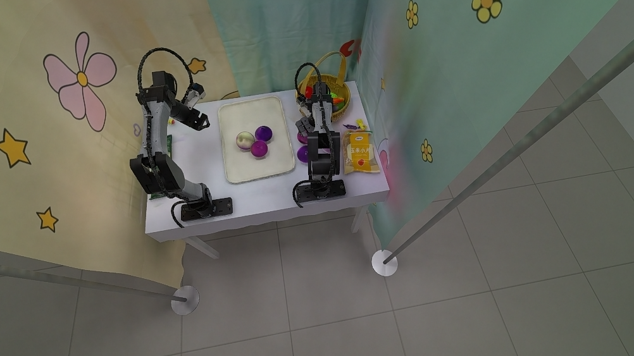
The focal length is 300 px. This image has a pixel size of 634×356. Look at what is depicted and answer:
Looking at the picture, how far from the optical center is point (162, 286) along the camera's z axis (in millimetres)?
1758

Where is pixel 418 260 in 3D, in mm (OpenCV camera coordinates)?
(626, 513, 1829)

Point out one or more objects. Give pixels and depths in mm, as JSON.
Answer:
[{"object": "yellow food bag", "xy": [361, 149], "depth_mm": 1266}]

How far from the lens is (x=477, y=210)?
197.3 centimetres

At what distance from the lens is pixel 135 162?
0.75 m

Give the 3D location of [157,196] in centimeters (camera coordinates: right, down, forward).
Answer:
(-64.4, 7.4, 119.0)

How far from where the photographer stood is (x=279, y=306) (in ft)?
5.62

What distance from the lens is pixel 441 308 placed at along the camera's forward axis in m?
1.71

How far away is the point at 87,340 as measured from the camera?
163.2cm

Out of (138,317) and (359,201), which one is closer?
(359,201)

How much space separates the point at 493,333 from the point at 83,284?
195.0 cm

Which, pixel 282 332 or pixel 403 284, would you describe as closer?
pixel 282 332

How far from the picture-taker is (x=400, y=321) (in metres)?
1.68

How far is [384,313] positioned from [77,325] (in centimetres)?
174.1

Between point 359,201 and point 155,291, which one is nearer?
point 359,201

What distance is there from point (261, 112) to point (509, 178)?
5.832ft

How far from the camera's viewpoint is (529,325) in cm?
167.3

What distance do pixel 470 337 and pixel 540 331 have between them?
40.0 cm
